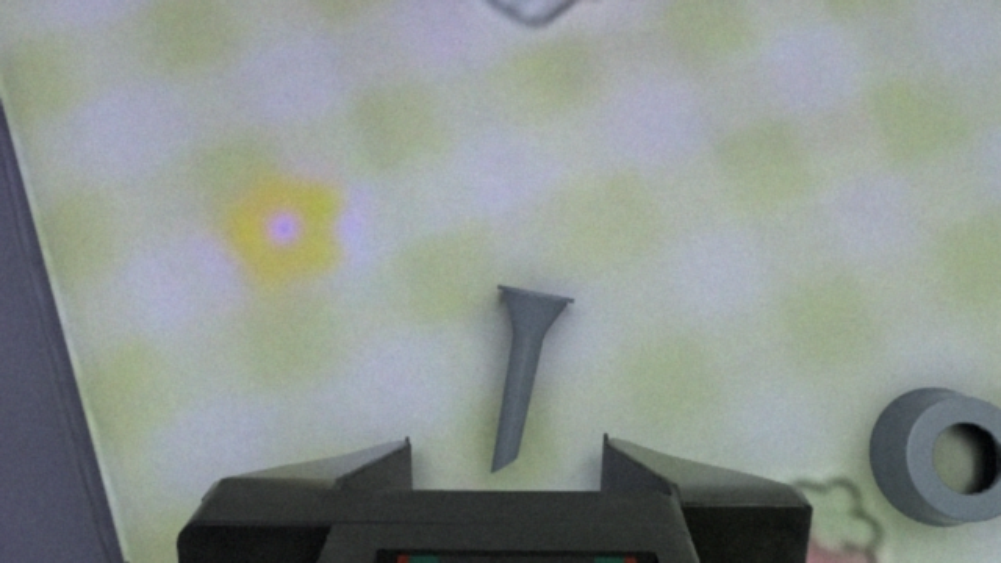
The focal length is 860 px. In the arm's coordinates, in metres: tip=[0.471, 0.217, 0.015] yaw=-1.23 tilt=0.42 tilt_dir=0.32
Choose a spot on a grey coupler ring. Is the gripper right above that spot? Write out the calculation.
Grey coupler ring: at (914, 482)
Going straight down, the gripper lands at: (504, 461)
Gap right in the picture ≈ 0.100 m
Gap up in the picture ≈ -0.006 m
Picture right, in the arm's axes = (cos(yaw), sin(yaw)) = (cos(-1.23), sin(-1.23)) = (0.334, -0.942)
Picture up, in the arm's axes = (-sin(yaw), cos(yaw)) = (0.942, 0.334)
Move = gap right × picture right + gap up × picture up = 0.100 × (0.334, -0.942) + (-0.006) × (0.942, 0.334) = (0.028, -0.096) m
Target = tip + move = (0.471, 0.217) + (0.028, -0.096) = (0.499, 0.121) m
Length of the move = √(0.028² + (-0.096)²) = 0.100 m
Lined up (within 0.02 m)? 0.100 ≥ 0.02, so no
